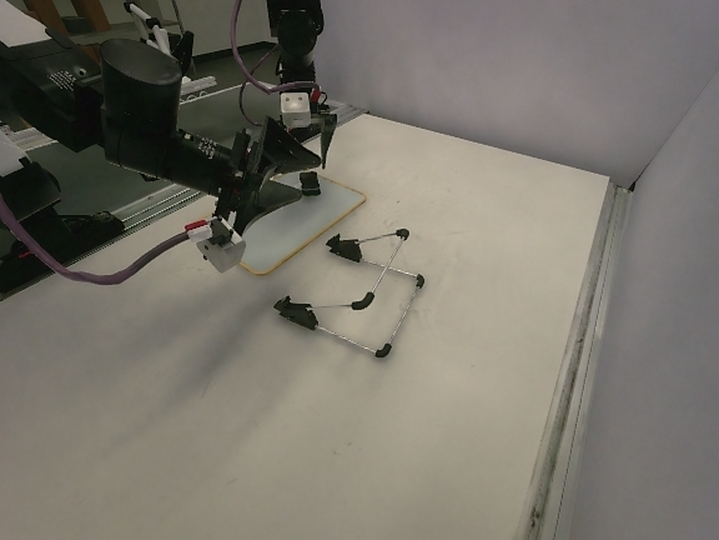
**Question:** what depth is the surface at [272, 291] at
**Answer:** 47.6 centimetres

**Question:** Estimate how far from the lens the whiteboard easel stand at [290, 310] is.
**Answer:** 41.9 centimetres

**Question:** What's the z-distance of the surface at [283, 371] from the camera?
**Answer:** 38.5 centimetres

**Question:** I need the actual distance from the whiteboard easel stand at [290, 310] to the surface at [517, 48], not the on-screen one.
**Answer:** 80.6 centimetres

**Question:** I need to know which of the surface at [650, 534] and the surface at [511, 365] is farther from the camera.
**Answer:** the surface at [511, 365]

